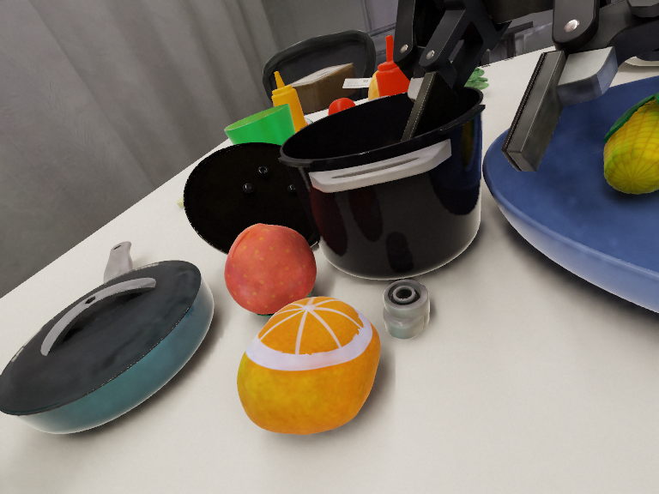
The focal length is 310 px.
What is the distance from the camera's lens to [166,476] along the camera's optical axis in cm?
12.7

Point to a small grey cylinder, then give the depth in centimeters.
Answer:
(408, 295), 15.4 centimeters

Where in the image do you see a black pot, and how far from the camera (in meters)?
[347, 185], 0.122 meters

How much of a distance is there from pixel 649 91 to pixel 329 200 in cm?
26.3

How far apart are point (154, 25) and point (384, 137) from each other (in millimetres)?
1167

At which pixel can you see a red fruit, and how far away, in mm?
(264, 275), 158 mm

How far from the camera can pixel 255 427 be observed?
0.437 ft

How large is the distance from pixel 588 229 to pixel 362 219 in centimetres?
11.8

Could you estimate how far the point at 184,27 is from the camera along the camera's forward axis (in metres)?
1.16

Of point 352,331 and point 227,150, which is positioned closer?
point 352,331

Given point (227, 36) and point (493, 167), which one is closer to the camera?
point (493, 167)

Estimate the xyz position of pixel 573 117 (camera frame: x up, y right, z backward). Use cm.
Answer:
(10.0, 18.9, -23.6)

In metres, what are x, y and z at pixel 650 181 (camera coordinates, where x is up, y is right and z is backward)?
(0.032, 0.155, -0.147)

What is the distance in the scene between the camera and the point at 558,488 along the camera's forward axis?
0.09 meters

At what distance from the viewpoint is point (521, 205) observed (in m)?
0.19

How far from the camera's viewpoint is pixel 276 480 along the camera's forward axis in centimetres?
11.4

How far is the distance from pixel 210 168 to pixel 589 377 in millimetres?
267

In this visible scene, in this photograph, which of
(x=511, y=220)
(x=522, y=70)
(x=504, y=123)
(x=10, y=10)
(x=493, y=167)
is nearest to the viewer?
(x=511, y=220)

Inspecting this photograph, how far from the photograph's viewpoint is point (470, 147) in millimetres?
144

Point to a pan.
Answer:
(191, 327)

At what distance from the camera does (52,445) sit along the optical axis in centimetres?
15.6
